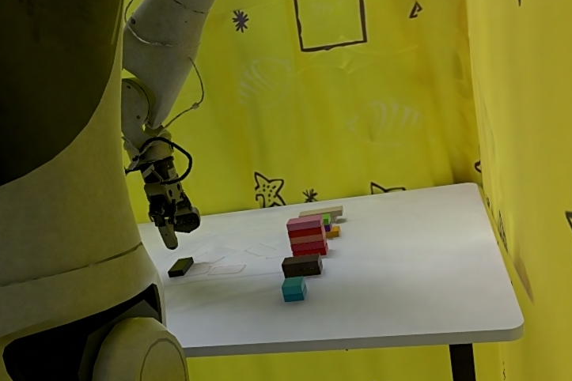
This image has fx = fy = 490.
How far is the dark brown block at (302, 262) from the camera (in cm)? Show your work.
True size ≈ 6.3 cm
Edge pixels: (281, 265), (321, 260)
Size in the image = √((321 - 281)² + (265 - 260)²) = 40 px
Distance from the camera = focal length × true size / size in the image = 490 × 6.3 / 40 = 77.2 cm
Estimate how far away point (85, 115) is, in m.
0.403
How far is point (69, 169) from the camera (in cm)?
39.0
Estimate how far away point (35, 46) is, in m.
0.354
